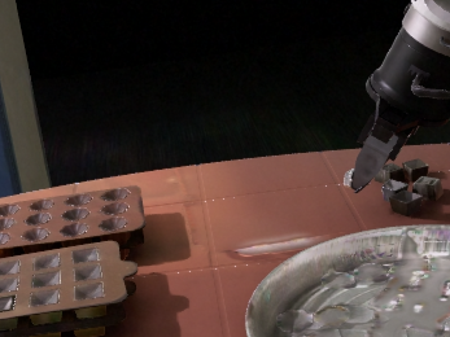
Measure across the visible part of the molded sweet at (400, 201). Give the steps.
Physical span ≈ 3.2 cm
Endpoints: (389, 197), (420, 208)
Span in pixels = √((420 − 389)² + (208 − 197)²) = 33 px
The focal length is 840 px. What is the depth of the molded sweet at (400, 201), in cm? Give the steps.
Depth = focal length × physical span / span in pixels = 840 × 3.2 / 33 = 81.5 cm
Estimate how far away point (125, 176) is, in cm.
104.0
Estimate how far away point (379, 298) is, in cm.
70.4
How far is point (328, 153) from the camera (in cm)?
101.4
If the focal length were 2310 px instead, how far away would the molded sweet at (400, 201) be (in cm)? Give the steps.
Depth = focal length × physical span / span in pixels = 2310 × 3.2 / 33 = 224.0 cm
